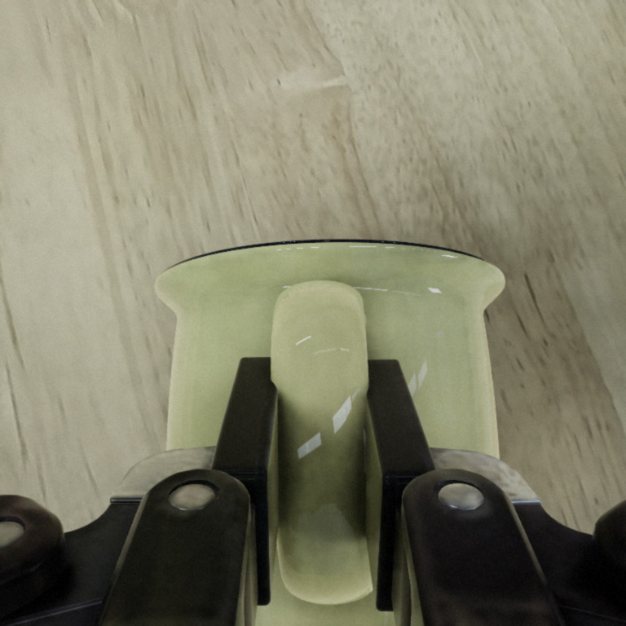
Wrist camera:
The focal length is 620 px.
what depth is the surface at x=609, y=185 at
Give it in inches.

Approximately 9in.

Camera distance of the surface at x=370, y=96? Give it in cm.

Approximately 25cm.

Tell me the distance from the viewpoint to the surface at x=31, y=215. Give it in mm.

Approximately 239mm.

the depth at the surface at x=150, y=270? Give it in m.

Approximately 0.23m.

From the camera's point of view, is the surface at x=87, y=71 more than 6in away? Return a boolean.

True

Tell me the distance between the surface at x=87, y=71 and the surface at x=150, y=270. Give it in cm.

Approximately 9cm.

